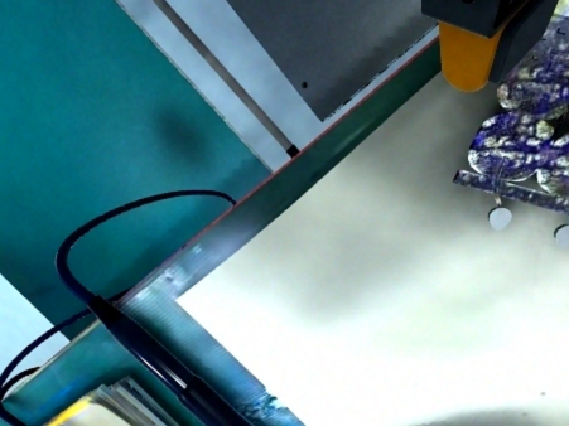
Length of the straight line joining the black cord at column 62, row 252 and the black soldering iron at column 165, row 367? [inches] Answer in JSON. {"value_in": 3.8}
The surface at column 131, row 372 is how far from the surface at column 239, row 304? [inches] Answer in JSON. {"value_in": 4.2}
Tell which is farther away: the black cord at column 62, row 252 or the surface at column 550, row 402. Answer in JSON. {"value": "black cord at column 62, row 252"}
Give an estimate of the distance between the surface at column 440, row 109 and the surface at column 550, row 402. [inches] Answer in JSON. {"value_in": 6.4}
